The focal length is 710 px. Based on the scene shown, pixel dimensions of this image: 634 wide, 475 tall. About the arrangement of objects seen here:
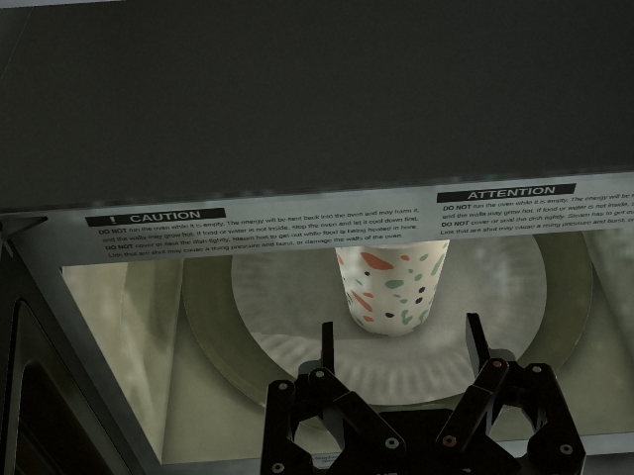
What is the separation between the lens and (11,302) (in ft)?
0.876

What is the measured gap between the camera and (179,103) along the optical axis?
12.26 inches

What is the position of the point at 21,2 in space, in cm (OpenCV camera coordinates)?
(-6.8, -5.4, 16.4)

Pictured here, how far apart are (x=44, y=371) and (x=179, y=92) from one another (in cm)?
13.2

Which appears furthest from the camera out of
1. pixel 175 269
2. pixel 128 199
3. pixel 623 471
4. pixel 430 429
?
pixel 175 269

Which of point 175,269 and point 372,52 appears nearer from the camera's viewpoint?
point 372,52

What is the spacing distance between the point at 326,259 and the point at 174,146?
25.8cm

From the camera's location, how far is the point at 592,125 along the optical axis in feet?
0.937

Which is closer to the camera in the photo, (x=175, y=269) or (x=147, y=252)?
(x=147, y=252)

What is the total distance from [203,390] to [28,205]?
0.234 m

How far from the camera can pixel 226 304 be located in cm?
51.5

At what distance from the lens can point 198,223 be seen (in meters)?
0.281

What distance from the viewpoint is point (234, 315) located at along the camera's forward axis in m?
0.508

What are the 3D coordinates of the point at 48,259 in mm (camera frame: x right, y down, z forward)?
(-111, 9, 295)

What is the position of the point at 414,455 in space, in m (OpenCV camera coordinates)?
(0.043, 0.095, 0.307)

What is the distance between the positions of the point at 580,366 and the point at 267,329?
0.691ft

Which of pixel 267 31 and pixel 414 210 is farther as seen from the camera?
pixel 267 31

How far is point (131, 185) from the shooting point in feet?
0.911

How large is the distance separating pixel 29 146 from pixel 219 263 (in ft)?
0.838

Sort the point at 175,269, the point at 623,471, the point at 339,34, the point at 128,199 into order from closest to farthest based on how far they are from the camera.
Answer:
the point at 128,199, the point at 339,34, the point at 623,471, the point at 175,269

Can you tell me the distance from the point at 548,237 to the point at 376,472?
297 mm

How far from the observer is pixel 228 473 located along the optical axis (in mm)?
455

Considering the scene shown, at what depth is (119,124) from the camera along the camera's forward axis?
0.998 feet
